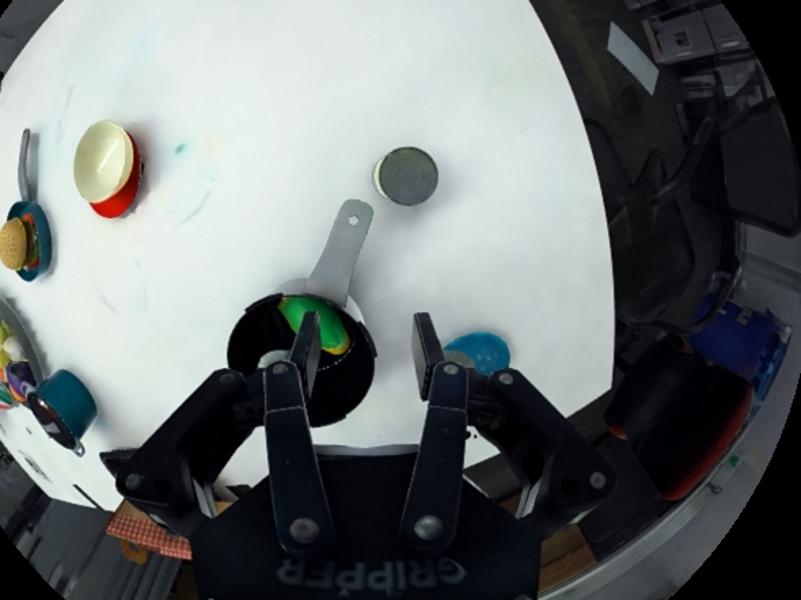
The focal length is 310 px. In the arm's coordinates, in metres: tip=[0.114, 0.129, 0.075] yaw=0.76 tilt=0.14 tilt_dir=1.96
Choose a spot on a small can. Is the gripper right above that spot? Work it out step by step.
Small can: pixel (416, 171)
Where the gripper would land: (358, 255)
Error right in the image ≈ 0.039 m
Error up in the image ≈ 0.076 m
Image right, in the arm's axes = (cos(yaw), sin(yaw)) = (cos(0.76), sin(0.76)) = (0.725, 0.689)
Image up, in the arm's axes = (-sin(yaw), cos(yaw)) = (-0.689, 0.725)
Move = error right × image right + error up × image up = 0.039 × (0.725, 0.689) + 0.076 × (-0.689, 0.725) = (-0.024, 0.082) m
New position = tip + move = (0.114, 0.129) + (-0.024, 0.082) = (0.090, 0.211) m
Length of the move = √((-0.024)² + 0.082²) = 0.085 m
Lined up (within 0.02 m)? 0.085 ≥ 0.02, so no
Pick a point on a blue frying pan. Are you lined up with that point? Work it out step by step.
Blue frying pan: pixel (46, 250)
Where the gripper would land: (358, 255)
Error right in the image ≈ -0.414 m
Error up in the image ≈ 0.023 m
Image right, in the arm's axes = (cos(yaw), sin(yaw)) = (cos(0.76), sin(0.76)) = (0.725, 0.689)
Image up, in the arm's axes = (-sin(yaw), cos(yaw)) = (-0.689, 0.725)
Move = error right × image right + error up × image up = -0.414 × (0.725, 0.689) + 0.023 × (-0.689, 0.725) = (-0.316, -0.269) m
New position = tip + move = (0.114, 0.129) + (-0.316, -0.269) = (-0.202, -0.140) m
Length of the move = √((-0.316)² + (-0.269)²) = 0.415 m
Lined up (within 0.02 m)? 0.415 ≥ 0.02, so no
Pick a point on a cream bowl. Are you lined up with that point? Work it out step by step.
Cream bowl: pixel (99, 179)
Where the gripper would land: (358, 255)
Error right in the image ≈ -0.275 m
Error up in the image ≈ 0.095 m
Image right, in the arm's axes = (cos(yaw), sin(yaw)) = (cos(0.76), sin(0.76)) = (0.725, 0.689)
Image up, in the arm's axes = (-sin(yaw), cos(yaw)) = (-0.689, 0.725)
Move = error right × image right + error up × image up = -0.275 × (0.725, 0.689) + 0.095 × (-0.689, 0.725) = (-0.265, -0.121) m
New position = tip + move = (0.114, 0.129) + (-0.265, -0.121) = (-0.151, 0.008) m
Length of the move = √((-0.265)² + (-0.121)²) = 0.291 m
Lined up (within 0.02 m)? 0.291 ≥ 0.02, so no
